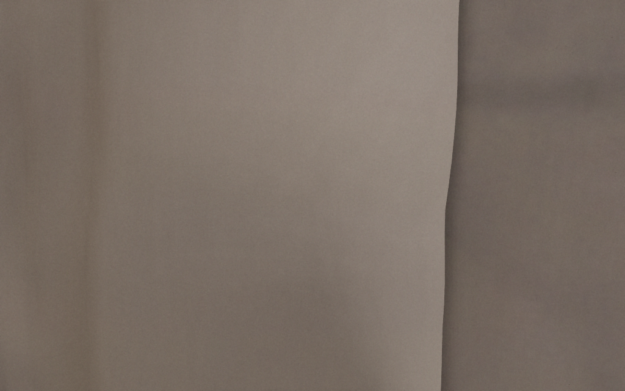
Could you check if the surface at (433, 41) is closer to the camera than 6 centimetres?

No

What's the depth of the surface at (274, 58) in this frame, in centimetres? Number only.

11.4

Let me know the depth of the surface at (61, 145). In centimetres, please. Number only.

12.3

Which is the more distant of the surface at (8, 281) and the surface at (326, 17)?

surface at (8, 281)

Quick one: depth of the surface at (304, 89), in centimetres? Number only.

11.5

